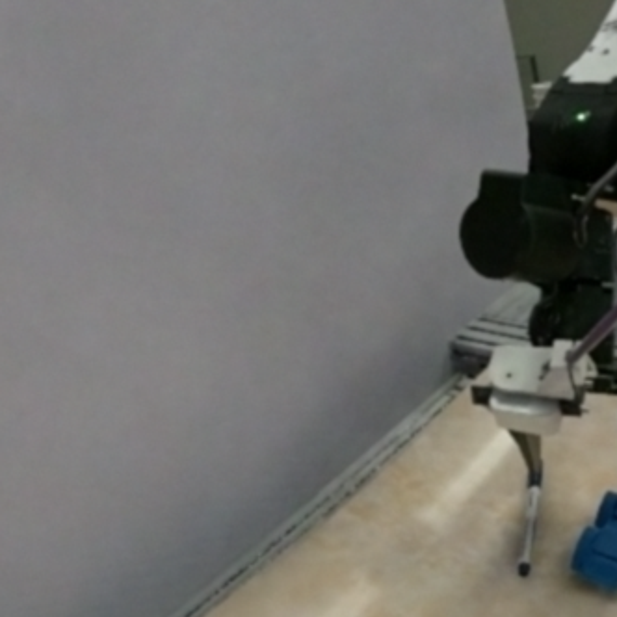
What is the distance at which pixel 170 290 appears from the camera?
514 millimetres

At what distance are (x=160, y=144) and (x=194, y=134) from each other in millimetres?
34

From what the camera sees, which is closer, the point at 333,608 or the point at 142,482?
the point at 333,608

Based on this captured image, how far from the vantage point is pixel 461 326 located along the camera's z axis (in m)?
0.85

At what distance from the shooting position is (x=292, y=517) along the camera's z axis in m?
0.63

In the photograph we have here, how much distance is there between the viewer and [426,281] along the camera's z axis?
2.563ft

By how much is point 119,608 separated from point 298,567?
0.543 feet

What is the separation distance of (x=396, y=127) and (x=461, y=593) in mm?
495

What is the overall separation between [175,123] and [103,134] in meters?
0.07

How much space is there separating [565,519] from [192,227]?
1.309 ft

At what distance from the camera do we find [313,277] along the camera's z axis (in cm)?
63.7

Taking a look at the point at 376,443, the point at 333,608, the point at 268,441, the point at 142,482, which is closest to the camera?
the point at 333,608

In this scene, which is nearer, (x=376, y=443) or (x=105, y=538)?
(x=105, y=538)

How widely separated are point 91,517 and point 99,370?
122 mm

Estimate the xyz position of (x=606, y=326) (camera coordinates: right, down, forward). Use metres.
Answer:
(0.137, 0.003, 0.275)

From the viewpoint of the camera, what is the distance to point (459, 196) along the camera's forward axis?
2.680 ft

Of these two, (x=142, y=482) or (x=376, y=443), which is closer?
(x=142, y=482)

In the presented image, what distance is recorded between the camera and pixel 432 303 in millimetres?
796

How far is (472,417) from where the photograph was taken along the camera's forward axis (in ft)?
2.18

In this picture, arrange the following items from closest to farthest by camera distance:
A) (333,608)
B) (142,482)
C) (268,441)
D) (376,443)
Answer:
(333,608), (142,482), (268,441), (376,443)

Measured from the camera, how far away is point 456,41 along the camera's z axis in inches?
30.93

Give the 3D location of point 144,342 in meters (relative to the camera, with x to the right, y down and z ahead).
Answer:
(-0.131, 0.026, 0.500)

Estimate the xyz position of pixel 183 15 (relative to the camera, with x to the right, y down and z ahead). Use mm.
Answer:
(-95, -249, 495)
